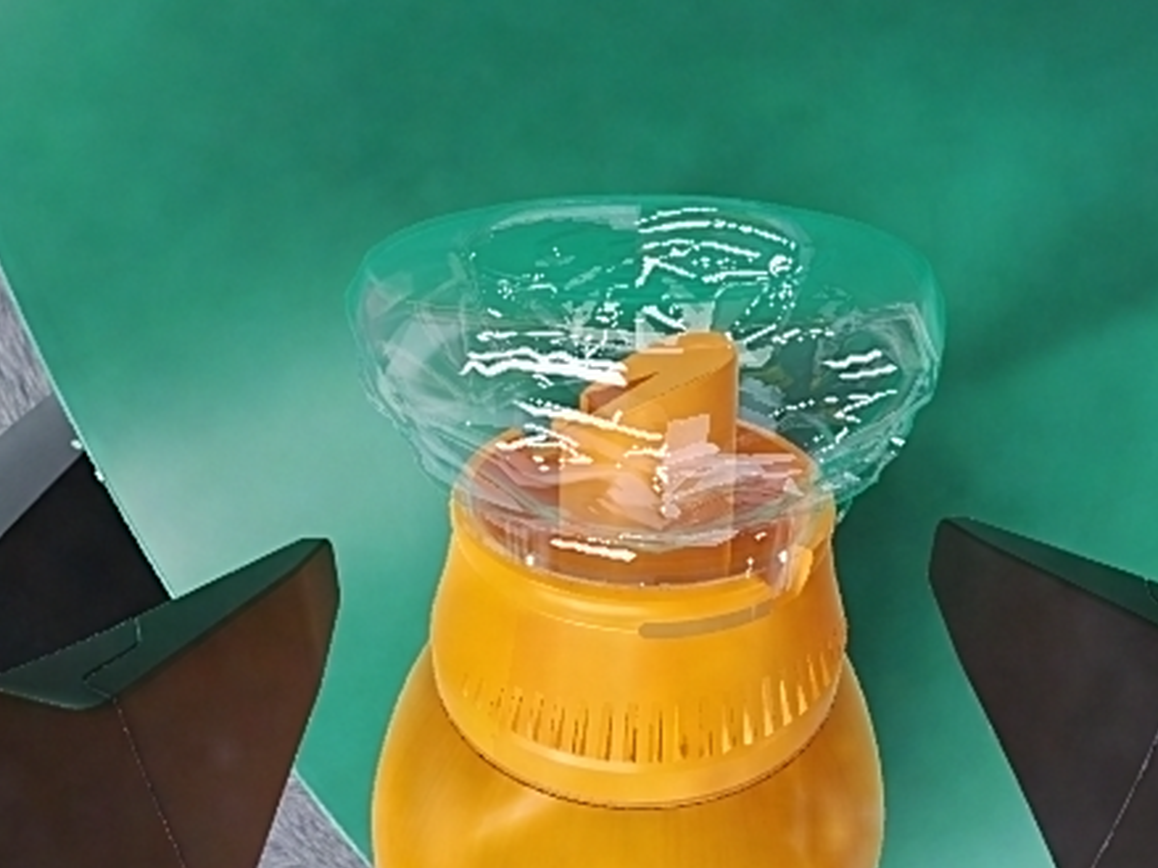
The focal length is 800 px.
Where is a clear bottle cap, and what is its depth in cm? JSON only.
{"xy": [576, 315], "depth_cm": 6.0}
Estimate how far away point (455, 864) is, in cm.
8.8
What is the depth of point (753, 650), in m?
0.079
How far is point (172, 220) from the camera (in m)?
0.118
